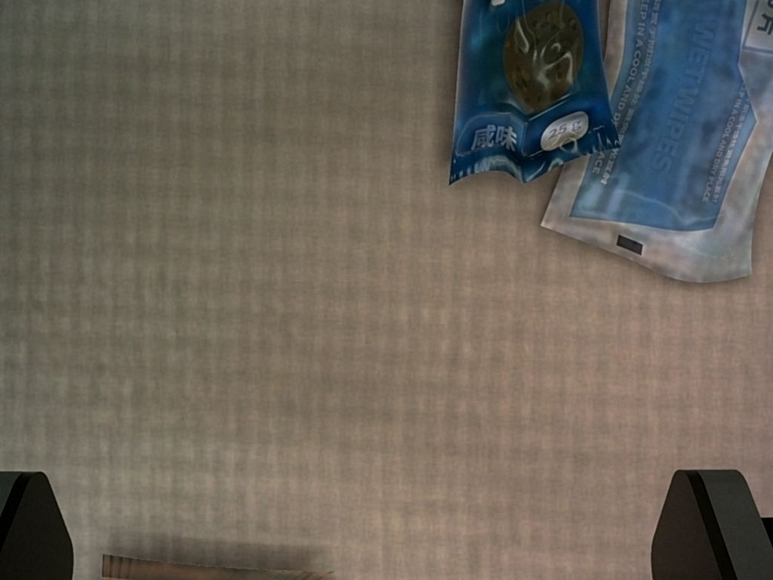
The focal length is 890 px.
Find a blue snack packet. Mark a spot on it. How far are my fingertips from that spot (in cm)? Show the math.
Where the fingertips would meet: pixel (361, 493), depth ≈ 11.6 cm
Blue snack packet: pixel (513, 64), depth ≈ 30.6 cm
Forward = object depth - fingertip depth = 30.6 - 11.6 = 19.0 cm
Right of the fingertips ≈ 4.7 cm
Down from the fingertips ≈ -10.4 cm
Straight-line distance = √(forward² + right² + down²) = √(19.0² + 4.7² + (-10.4)²) = 22.2 cm
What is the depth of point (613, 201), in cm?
33.1
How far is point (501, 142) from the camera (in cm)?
32.1
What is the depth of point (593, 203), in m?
0.33
